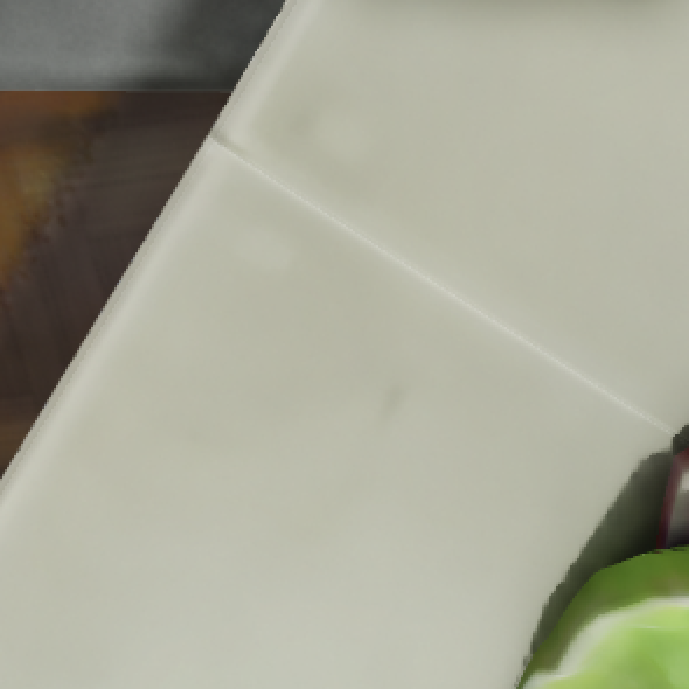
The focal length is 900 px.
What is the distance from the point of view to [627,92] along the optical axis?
21.2 centimetres

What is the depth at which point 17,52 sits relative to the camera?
2.492 feet

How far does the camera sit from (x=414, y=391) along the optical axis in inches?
10.09

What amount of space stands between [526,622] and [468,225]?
126 millimetres

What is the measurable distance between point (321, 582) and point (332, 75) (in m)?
0.15

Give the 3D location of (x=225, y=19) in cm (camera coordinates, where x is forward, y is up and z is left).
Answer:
(71.8, 26.1, 9.5)

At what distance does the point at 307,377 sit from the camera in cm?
26.0

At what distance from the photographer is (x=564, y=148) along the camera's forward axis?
221 mm

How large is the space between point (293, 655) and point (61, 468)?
0.09m

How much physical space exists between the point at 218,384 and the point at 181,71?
0.55m

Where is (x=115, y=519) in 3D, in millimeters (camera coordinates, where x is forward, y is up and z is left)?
(288, -49, 65)

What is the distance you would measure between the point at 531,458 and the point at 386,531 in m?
0.05

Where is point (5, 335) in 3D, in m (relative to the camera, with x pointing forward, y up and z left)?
(1.108, 0.018, 0.378)

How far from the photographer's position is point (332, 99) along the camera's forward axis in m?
0.23

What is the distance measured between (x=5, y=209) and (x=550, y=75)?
930mm

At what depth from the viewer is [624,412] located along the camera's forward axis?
249 mm

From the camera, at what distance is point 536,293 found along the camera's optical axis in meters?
0.24

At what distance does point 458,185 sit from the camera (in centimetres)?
23.0
